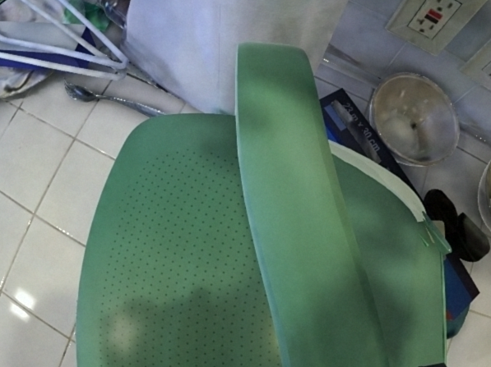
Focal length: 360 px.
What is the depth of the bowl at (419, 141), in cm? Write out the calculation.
Real span ~ 12.7 cm
Edge pixels: (384, 79), (445, 160)
Apparent span = sqrt((445 - 384)**2 + (160 - 79)**2) = 101 px
Distance = focal length * real span / apparent span = 360 * 12.7 / 101 = 45.3 cm
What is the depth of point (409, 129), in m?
0.491
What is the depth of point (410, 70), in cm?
45.8
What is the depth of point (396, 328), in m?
0.172
